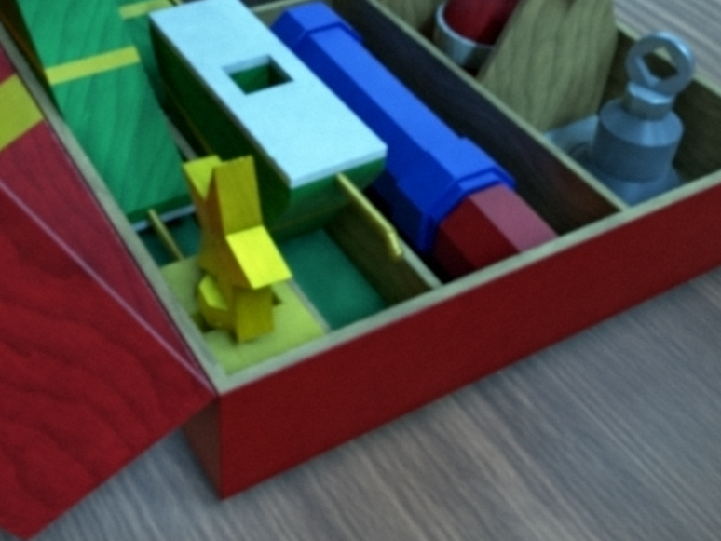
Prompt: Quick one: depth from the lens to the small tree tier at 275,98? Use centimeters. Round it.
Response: approximately 25 centimeters

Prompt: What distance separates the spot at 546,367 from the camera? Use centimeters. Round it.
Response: approximately 27 centimeters

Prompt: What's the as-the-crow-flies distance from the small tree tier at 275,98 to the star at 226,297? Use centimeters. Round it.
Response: approximately 6 centimeters

